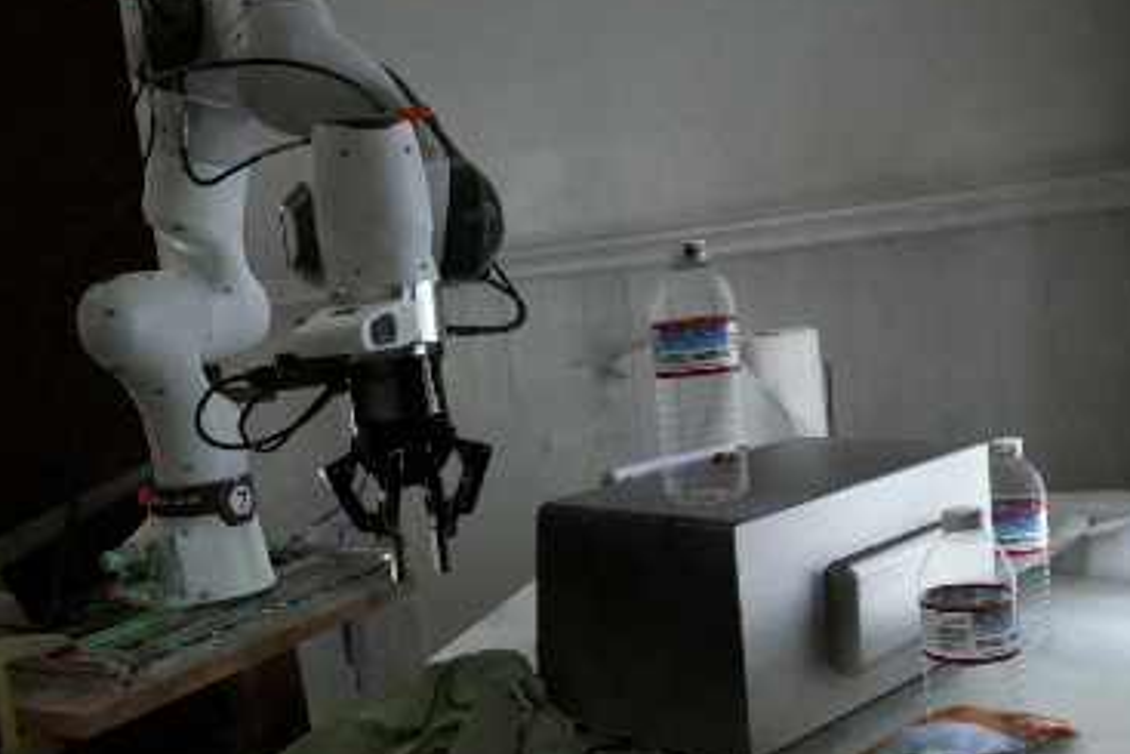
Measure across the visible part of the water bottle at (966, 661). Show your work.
Real size ≈ 6.1 cm
Opposite edges: (924, 663), (1018, 659)
Size in the image = √((1018 - 924)² + (663 - 659)²) = 94 px
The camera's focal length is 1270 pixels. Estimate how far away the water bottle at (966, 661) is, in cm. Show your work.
Depth = focal length · real size / size in the image = 1270 · 6.1 / 94 = 82.4 cm
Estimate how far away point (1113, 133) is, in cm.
214.7
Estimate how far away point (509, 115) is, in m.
2.476
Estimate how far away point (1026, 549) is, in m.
1.126
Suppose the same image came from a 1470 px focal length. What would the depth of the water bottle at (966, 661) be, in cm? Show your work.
Depth = focal length · real size / size in the image = 1470 · 6.1 / 94 = 95.4 cm
